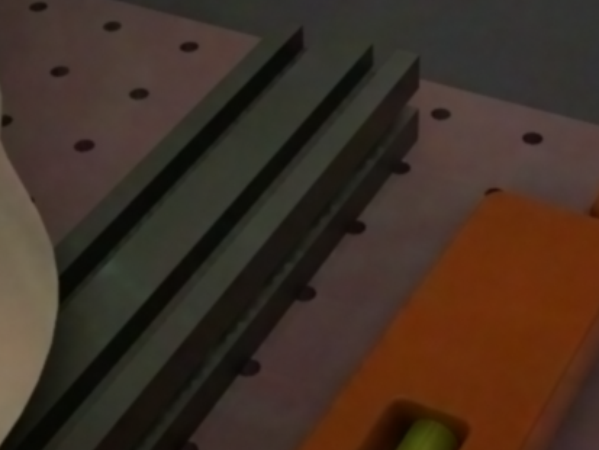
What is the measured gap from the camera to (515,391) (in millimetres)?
252

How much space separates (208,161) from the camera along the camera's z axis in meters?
0.30

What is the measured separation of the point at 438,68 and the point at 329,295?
0.377 ft

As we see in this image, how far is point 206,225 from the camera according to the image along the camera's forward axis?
283 millimetres

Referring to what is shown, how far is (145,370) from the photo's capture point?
251mm

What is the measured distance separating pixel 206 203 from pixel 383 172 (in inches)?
2.27

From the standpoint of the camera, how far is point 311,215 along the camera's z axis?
0.30 m

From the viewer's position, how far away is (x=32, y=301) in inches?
8.94

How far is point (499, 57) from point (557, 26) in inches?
0.98

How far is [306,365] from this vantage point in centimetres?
28.5

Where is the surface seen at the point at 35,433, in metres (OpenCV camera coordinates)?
(-0.047, 0.037, 0.243)

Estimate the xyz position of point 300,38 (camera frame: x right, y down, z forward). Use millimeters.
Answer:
(0, -47, 343)

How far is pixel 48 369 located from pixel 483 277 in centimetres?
8.9

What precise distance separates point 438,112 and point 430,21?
0.07m

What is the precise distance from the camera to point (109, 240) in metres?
0.29

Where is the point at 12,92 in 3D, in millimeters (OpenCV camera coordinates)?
(-76, -35, 369)

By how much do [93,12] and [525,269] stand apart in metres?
0.17

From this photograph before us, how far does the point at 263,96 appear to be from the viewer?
0.33 m
